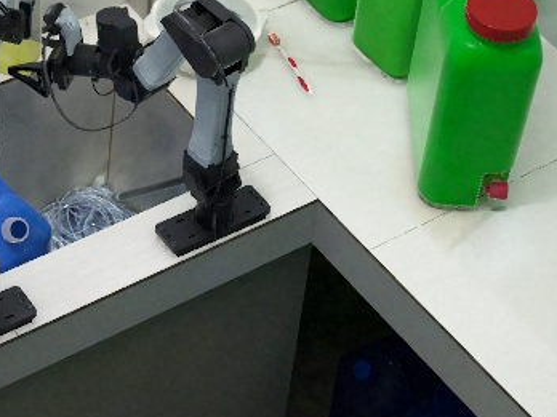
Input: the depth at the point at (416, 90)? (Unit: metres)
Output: 3.21
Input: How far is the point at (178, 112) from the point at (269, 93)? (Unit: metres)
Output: 0.17
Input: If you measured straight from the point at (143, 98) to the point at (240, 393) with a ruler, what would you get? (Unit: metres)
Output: 0.79
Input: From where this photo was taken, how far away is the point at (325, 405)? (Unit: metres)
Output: 3.96
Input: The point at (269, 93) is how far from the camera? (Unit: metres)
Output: 3.33
